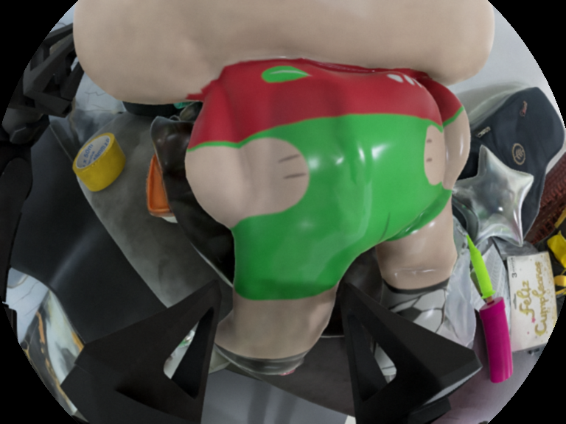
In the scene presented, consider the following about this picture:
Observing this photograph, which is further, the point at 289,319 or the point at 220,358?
the point at 220,358

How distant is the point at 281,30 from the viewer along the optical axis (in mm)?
62

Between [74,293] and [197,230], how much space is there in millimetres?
626

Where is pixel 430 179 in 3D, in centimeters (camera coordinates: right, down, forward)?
(6.9, -1.5, 7.7)

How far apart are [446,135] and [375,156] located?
6.4cm

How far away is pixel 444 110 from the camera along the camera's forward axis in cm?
7.7

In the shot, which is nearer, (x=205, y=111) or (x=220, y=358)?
(x=205, y=111)

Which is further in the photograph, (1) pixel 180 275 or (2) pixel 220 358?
(2) pixel 220 358

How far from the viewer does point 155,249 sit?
0.740 ft

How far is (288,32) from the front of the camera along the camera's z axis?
63 millimetres

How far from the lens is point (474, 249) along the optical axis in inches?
9.16

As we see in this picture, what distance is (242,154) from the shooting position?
82 millimetres

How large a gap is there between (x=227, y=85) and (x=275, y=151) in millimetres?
51

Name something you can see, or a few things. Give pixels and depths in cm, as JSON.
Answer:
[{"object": "silver star balloon", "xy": [496, 199], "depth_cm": 20.6}]

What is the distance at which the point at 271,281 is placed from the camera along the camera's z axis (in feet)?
0.269

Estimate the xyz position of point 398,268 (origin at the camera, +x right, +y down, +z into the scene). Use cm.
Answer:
(6.5, 3.2, 9.8)

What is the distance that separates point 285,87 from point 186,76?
0.061 m

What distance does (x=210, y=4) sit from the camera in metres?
0.047
